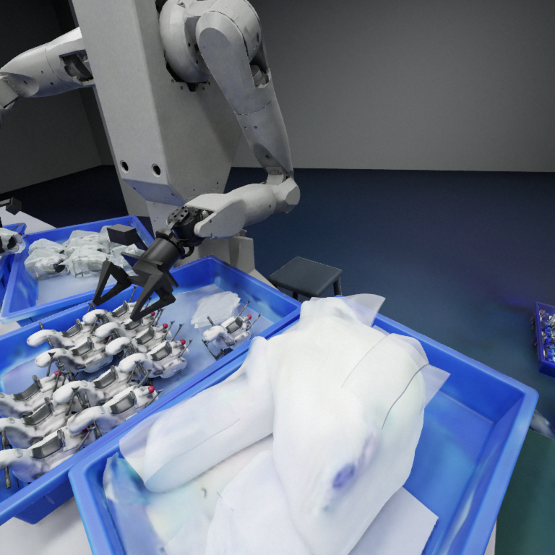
<question>If I'm looking through this camera, how far away is pixel (9,407) in centimeters? Tell me briefly.</question>
<answer>It's 46.0cm away.</answer>
<question>If I'm looking through this camera, how far away is pixel (363,412) in centimeters? Tell me briefly.</question>
<answer>It's 35.1cm away.</answer>
<question>If I'm looking through this camera, how far away is pixel (27,69) in centimeters? Tell me briefly.</question>
<answer>It's 83.3cm away.</answer>
